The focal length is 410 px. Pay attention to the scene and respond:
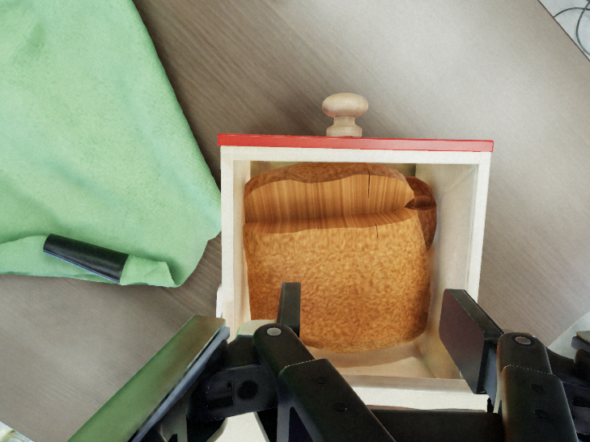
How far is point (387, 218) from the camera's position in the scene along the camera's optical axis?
212 mm

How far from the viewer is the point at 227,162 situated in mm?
170

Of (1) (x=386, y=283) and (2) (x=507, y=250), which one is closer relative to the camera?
(1) (x=386, y=283)

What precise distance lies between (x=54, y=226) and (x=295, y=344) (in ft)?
0.724

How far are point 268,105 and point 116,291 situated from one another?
0.524ft

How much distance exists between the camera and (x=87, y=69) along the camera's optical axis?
24.1cm

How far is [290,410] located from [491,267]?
232 mm

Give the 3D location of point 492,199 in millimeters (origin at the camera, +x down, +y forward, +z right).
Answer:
(-14, 268, 129)

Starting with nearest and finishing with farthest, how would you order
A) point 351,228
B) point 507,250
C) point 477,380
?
point 477,380 → point 351,228 → point 507,250

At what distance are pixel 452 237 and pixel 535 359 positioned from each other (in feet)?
0.321

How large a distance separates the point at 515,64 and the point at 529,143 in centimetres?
4.9

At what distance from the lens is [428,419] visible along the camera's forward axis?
0.288ft

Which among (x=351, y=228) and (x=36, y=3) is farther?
(x=36, y=3)

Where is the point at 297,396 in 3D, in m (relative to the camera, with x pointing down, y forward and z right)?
(0.037, 0.086, 0.001)

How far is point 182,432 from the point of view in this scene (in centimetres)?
9.3

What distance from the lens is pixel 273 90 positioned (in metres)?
0.249

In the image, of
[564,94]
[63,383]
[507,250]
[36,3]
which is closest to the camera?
[36,3]

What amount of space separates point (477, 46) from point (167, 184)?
205mm

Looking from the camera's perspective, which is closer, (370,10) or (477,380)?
(477,380)

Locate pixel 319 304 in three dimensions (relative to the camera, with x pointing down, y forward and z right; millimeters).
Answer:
(42, 208, 12)

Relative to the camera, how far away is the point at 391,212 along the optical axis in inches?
8.75

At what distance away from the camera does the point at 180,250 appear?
0.271 m

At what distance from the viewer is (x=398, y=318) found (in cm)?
21.5
